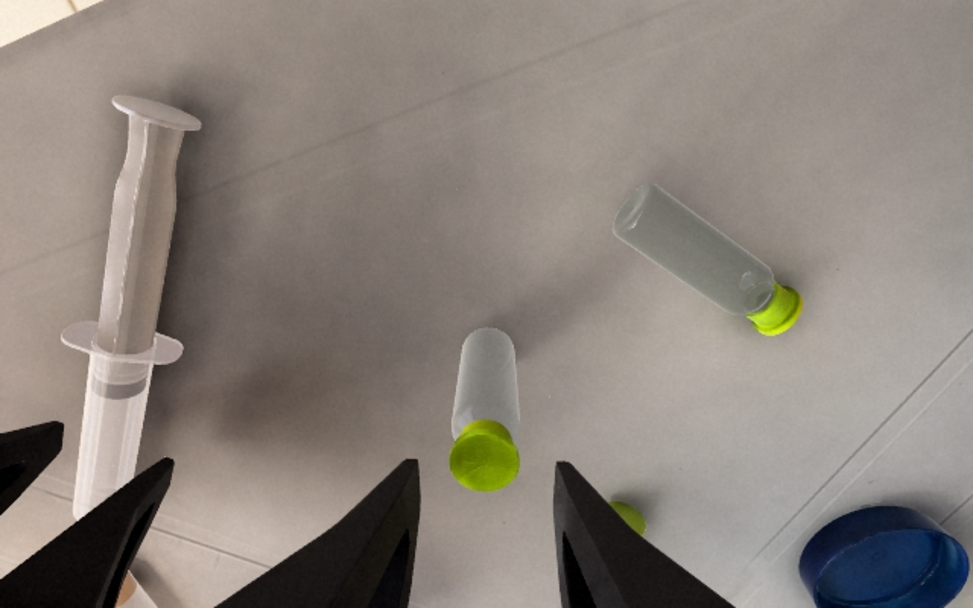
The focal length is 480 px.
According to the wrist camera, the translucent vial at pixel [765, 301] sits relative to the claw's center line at 2.5 centimetres up.
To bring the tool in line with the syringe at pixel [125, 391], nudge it left.
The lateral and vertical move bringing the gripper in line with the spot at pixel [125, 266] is 11.0 centimetres to the left and 3.6 centimetres up.
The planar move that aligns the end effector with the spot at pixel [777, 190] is 9.2 centimetres to the right and 5.6 centimetres up.
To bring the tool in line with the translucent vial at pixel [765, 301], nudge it right.
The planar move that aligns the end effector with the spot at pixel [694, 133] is 6.2 centimetres to the right and 7.4 centimetres up.
